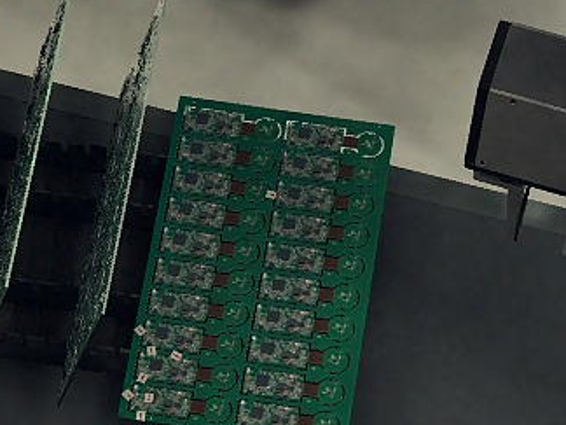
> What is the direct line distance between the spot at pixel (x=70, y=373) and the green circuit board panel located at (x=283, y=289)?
Roughly 0.5 ft.
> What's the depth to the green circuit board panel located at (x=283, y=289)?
Roughly 6.1 ft.
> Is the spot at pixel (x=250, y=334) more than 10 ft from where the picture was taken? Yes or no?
No.
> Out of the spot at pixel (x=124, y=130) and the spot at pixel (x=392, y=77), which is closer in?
The spot at pixel (x=124, y=130).
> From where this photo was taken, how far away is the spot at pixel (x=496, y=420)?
Roughly 6.1 ft.
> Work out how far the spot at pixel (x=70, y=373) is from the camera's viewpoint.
Roughly 5.9 ft.
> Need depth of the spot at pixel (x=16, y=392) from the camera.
Roughly 6.1 ft.
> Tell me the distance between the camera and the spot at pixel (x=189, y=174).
Roughly 6.2 ft.
